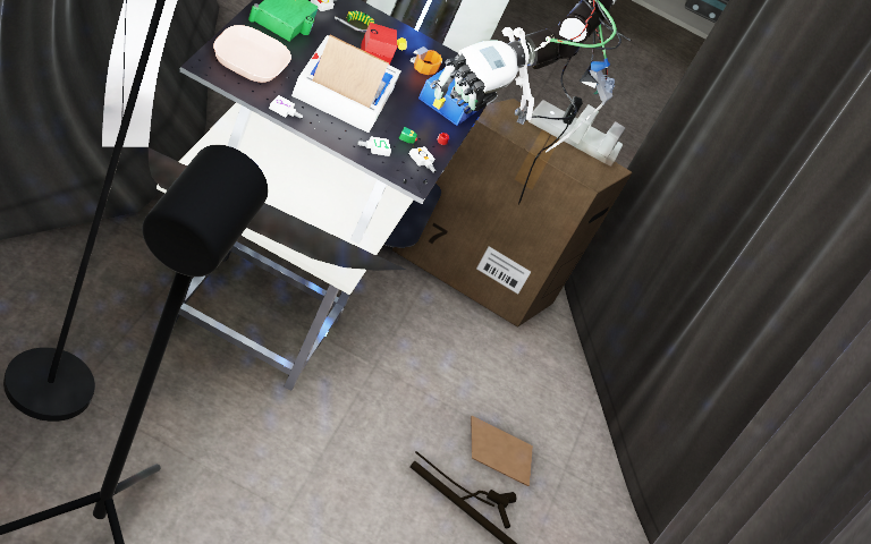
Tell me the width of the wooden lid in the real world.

0.11m

